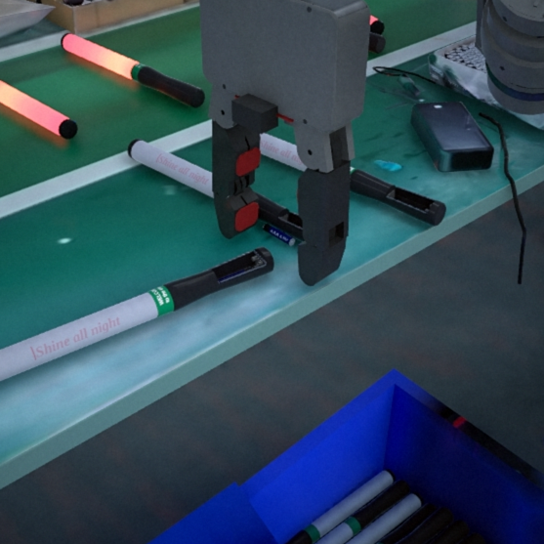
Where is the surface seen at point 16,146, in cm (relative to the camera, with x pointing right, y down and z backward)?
(-35.4, -17.4, -114.0)

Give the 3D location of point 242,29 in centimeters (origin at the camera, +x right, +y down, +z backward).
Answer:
(-2.8, -22.7, -77.7)

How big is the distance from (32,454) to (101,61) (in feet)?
2.616

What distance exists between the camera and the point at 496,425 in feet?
5.742

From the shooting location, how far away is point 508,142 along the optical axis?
3.788 ft

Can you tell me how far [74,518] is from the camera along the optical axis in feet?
5.100

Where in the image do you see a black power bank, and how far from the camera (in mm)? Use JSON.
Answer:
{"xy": [463, 139], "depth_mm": 1095}

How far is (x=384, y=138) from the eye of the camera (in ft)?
3.810

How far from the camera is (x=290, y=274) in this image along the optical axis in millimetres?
910

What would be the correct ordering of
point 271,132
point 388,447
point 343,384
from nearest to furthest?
point 271,132 < point 388,447 < point 343,384

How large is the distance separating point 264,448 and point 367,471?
27.3cm

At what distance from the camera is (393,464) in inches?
59.54

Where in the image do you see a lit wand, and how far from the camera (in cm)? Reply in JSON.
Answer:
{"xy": [25, 104], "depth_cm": 118.5}

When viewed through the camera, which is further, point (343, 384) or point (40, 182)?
point (343, 384)

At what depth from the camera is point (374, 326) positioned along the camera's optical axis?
1997 mm

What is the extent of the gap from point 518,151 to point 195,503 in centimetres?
89.6

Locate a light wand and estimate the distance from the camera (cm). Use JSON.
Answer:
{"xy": [57, 346], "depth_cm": 78.4}

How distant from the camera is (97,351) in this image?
81.0 centimetres

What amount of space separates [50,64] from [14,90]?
0.530ft
